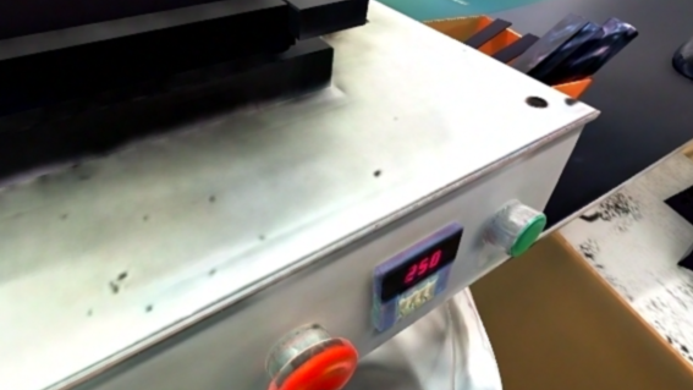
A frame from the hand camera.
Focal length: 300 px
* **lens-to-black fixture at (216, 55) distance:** 0.099 meters
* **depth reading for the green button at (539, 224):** 0.179 meters
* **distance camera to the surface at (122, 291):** 0.081 meters
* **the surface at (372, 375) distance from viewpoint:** 0.298 meters
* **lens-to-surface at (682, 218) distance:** 0.536 meters
